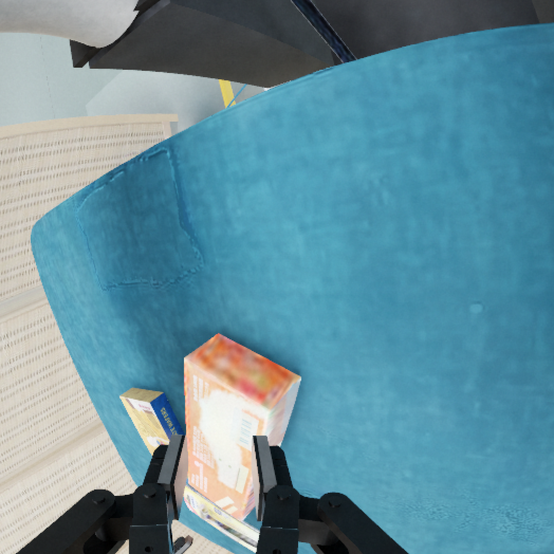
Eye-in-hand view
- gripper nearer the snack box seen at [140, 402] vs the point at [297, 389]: The point at [297, 389].
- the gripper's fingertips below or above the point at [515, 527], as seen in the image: Above.
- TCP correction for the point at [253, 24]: Right 3 cm and up 34 cm.
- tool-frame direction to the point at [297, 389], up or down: Down.
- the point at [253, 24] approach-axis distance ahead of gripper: 23 cm.
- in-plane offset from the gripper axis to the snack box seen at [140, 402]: Left 12 cm and down 13 cm.
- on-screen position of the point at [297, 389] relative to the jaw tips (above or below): Above.
